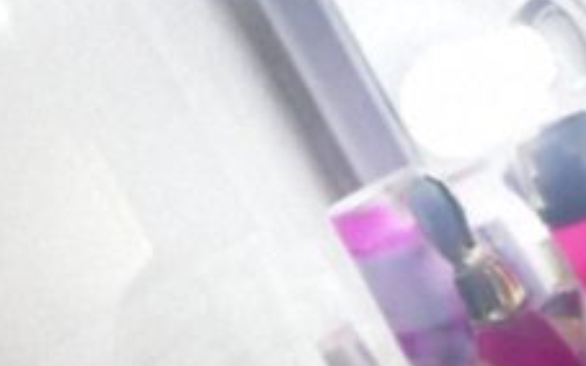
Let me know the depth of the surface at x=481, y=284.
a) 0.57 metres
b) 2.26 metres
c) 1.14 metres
a
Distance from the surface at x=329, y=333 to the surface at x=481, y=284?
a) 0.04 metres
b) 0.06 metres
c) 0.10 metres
c
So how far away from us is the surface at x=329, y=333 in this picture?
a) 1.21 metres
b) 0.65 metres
b
